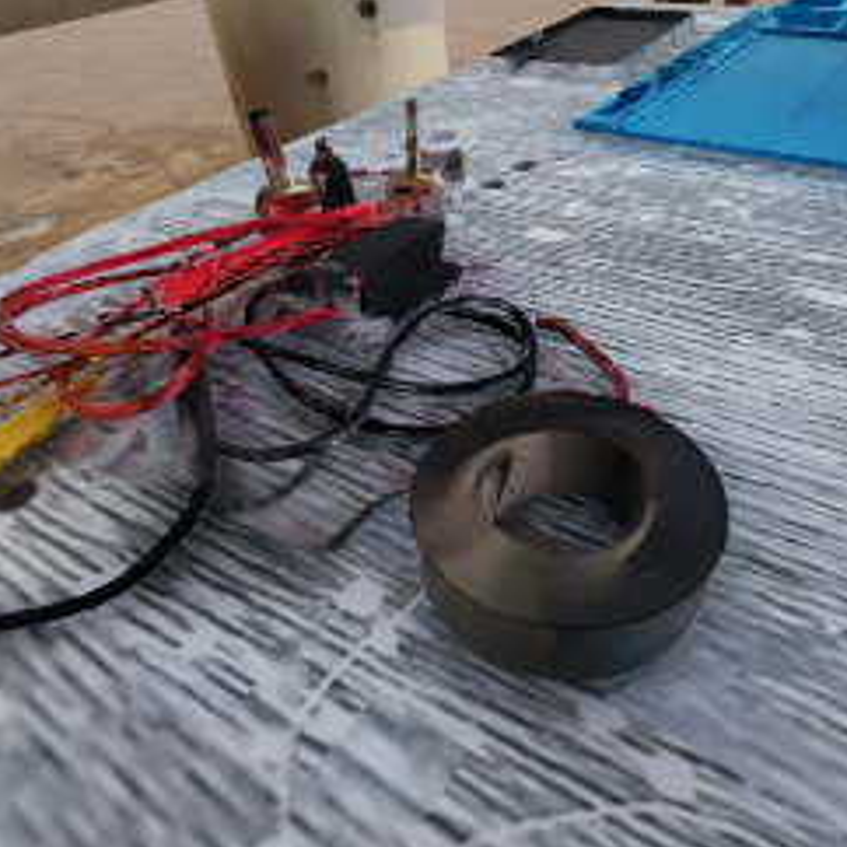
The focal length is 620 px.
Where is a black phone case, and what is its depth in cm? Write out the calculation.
Pixel: (621, 50)
Edge pixels: (504, 45), (667, 45)
Span in pixels = 667 - 504 = 163 px
Actual span ~ 11.0 cm
Depth = focal length * actual span / span in pixels = 620 * 11.0 / 163 = 41.8 cm
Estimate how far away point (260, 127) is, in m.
0.211
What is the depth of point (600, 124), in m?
0.308
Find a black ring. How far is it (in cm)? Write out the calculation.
Pixel: (456, 551)
Edge pixels: (413, 537), (728, 537)
Span in pixels = 728 - 413 = 315 px
Actual span ~ 5.6 cm
Depth = focal length * actual span / span in pixels = 620 * 5.6 / 315 = 11.0 cm
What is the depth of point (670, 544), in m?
0.109
